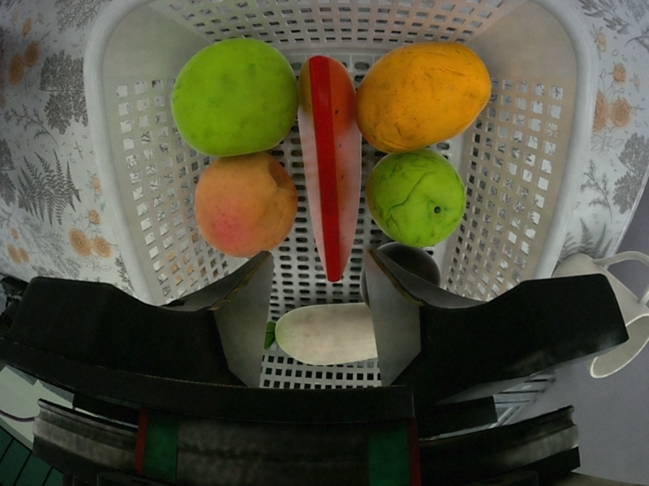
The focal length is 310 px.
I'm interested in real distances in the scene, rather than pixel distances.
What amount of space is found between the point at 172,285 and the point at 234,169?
9.7cm

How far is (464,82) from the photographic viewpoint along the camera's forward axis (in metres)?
0.141

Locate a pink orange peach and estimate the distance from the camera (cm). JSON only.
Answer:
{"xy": [239, 213], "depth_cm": 17.7}

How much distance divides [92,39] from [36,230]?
0.357 m

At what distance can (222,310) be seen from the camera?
0.076 meters

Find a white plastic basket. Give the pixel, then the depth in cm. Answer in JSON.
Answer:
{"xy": [517, 51], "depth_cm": 13.1}

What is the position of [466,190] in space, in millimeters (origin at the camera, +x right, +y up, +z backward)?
(110, 41, -222)

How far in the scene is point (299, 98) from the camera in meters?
0.180

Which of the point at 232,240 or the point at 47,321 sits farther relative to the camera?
the point at 232,240

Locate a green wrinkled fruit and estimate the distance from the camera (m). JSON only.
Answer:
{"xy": [431, 193], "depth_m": 0.171}

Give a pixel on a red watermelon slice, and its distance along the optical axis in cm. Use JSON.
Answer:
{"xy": [331, 209], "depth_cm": 18.8}

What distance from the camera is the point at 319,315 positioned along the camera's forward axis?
10.53 inches

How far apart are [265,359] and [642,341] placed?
0.394 m

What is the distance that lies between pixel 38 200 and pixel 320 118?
387mm

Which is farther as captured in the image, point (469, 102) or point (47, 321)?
point (469, 102)

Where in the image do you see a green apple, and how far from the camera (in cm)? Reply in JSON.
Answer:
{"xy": [209, 97], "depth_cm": 13.8}

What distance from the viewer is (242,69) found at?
0.137m

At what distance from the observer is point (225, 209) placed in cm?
17.6

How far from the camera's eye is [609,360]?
0.667ft

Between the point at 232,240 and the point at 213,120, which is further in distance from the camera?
the point at 232,240

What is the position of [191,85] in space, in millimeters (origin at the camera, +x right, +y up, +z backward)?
(-69, 82, -137)

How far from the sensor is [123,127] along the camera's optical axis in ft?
0.762
